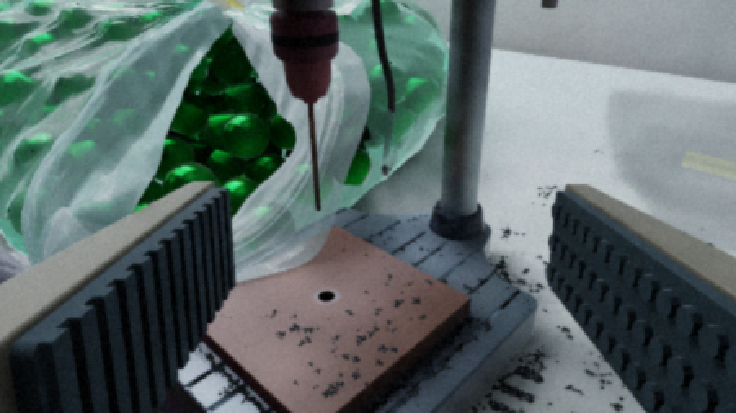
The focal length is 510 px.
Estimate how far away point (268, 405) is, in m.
0.227
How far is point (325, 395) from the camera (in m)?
0.219
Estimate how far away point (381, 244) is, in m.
0.340
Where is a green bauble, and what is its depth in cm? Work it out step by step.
Position in the image: (242, 137)
Endpoints: (222, 135), (268, 135)
Span in the image = 268 − 222 = 46 px
Physical span ≈ 3.6 cm
Depth = focal length × physical span / span in the image = 510 × 3.6 / 46 = 39.9 cm
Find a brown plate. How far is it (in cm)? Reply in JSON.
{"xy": [310, 377], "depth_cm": 22.8}
